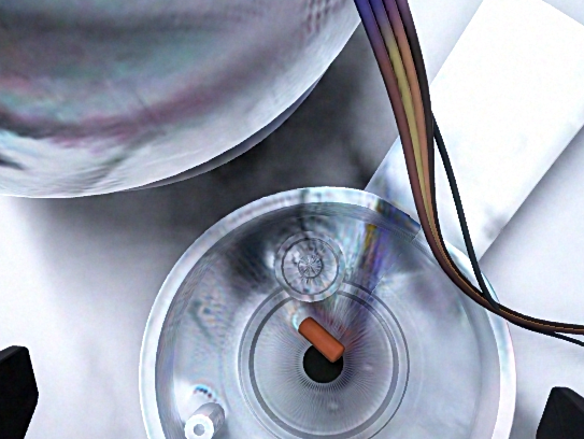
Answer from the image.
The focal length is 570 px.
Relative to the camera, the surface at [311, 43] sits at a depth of 7.5 centimeters.
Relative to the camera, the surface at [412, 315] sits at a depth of 13.9 centimeters.
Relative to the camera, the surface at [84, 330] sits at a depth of 15.0 centimeters.
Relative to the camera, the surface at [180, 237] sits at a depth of 15.2 centimeters.
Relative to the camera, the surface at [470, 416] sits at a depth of 12.8 centimeters.
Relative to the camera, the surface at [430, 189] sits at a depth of 8.8 centimeters.
